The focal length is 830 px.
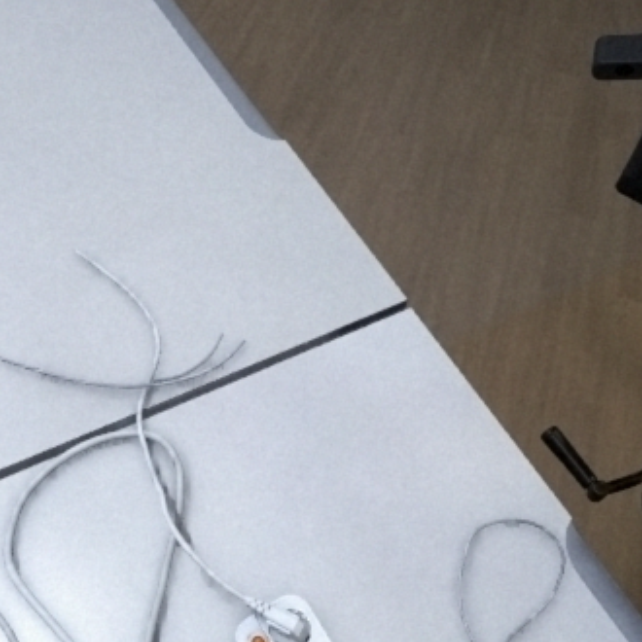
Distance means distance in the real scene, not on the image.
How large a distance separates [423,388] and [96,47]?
73.5 cm

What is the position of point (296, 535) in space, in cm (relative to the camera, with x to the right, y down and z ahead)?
(-2.5, 22.1, 83.4)

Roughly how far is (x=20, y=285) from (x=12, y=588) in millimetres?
380

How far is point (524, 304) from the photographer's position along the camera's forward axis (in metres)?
2.00

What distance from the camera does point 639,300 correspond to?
2039 millimetres

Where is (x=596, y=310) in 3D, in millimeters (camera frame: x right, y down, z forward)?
(655, -19, 2009)

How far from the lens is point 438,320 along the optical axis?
6.397ft

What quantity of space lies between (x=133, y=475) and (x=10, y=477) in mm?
126

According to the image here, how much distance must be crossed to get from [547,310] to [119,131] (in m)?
1.18

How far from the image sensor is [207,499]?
33.50 inches

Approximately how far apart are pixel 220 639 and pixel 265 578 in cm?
7.4

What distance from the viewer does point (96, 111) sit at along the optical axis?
119.7 centimetres

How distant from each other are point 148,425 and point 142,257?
241mm

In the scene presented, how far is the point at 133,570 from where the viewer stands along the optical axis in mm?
797

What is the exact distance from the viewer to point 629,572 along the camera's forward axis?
63.13 inches

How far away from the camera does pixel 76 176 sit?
111.9cm

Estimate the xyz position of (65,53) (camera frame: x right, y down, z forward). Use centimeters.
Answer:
(-37.7, -38.9, 126.9)

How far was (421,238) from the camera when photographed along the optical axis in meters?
2.10
